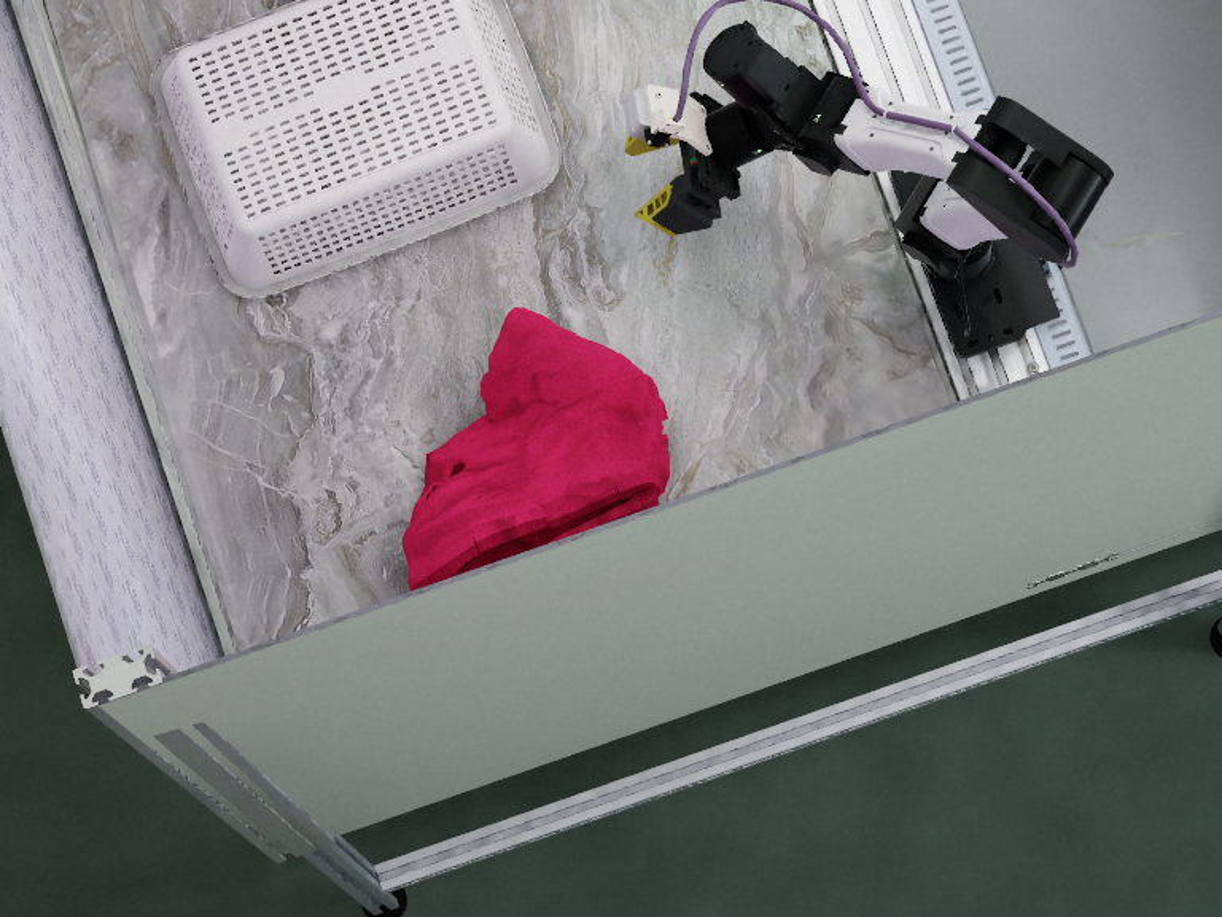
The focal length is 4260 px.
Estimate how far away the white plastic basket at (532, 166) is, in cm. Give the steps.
Real span ≈ 35.7 cm
Opposite edges: (181, 187), (527, 55)
Span in the image = √((527 - 181)² + (187 - 55)²) = 370 px
Distance from the camera = focal length × real span / span in the image = 4260 × 35.7 / 370 = 411.0 cm
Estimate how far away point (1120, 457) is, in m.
3.499
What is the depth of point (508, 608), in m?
3.234
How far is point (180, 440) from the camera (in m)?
4.056
